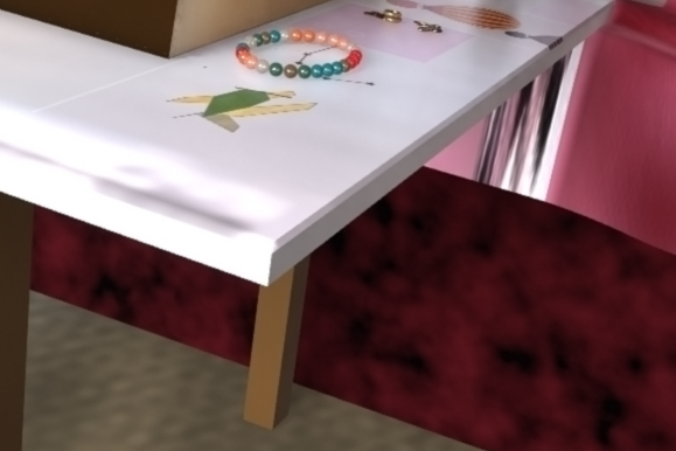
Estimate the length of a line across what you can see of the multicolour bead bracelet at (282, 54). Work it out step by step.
Physical span: about 7.5 cm
Endpoints: (236, 54), (361, 54)
Apparent span = 361 - 236 = 125 px
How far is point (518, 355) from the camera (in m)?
1.046
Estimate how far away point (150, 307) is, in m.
1.163
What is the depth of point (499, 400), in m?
1.065
